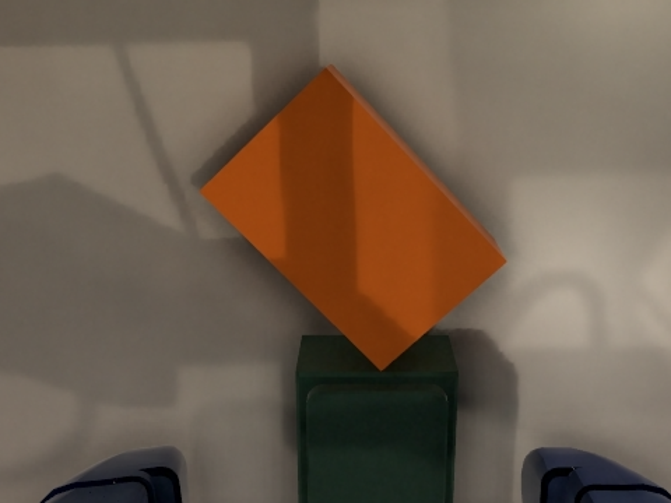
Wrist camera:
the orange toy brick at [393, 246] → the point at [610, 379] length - 3 centimetres
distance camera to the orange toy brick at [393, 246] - 7 centimetres
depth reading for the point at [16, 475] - 9 centimetres
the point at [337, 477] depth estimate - 8 centimetres
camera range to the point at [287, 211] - 7 centimetres
